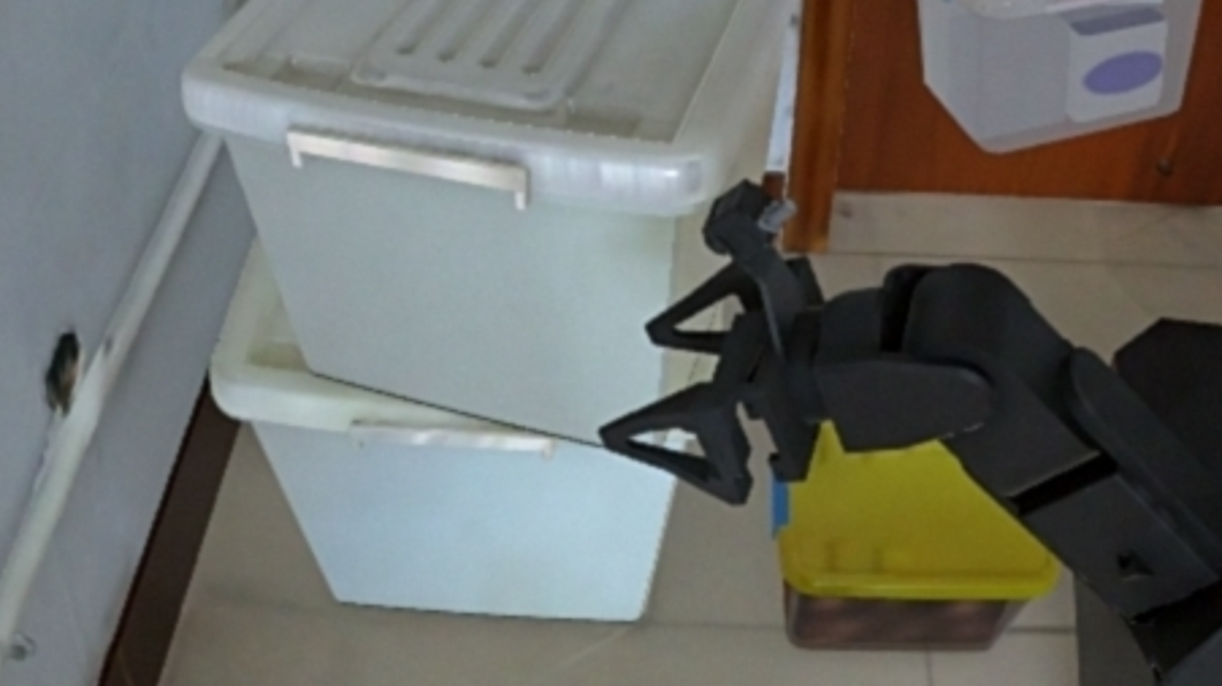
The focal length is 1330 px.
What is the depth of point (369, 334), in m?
1.03
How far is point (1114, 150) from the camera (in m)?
1.71
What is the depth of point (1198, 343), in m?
1.24
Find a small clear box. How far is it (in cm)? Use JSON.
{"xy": [1017, 107], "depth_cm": 109.9}
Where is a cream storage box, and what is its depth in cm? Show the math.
Location: (456, 546)
Endpoints: (292, 510), (663, 533)
Size in the image = √((663 − 292)² + (533 − 510)²) = 372 px
Actual size ≈ 35.2 cm
Depth = focal length × actual size ÷ size in the image = 1330 × 35.2 ÷ 372 = 125.8 cm
